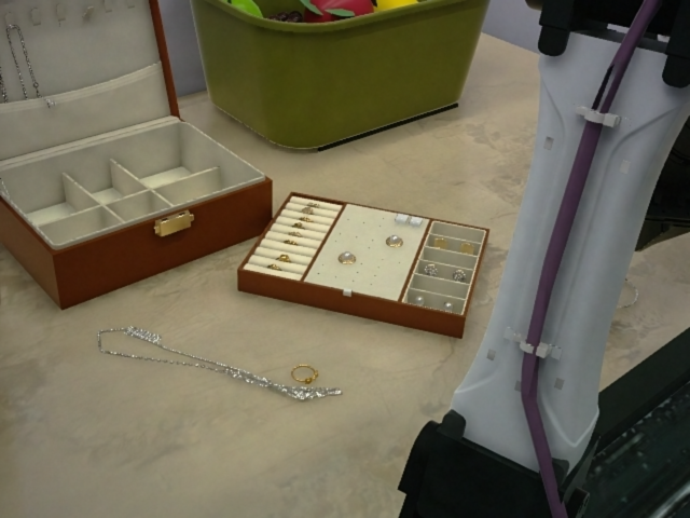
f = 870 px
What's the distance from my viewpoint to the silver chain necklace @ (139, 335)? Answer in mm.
That's 734 mm.
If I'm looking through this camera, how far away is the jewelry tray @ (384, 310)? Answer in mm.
Maybe 761 mm.
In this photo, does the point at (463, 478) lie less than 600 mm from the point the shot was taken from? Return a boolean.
true
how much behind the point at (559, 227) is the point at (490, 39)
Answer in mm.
Approximately 1038 mm.
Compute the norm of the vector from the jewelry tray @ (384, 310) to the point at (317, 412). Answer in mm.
About 129 mm.
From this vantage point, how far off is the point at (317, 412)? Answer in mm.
That's 672 mm.
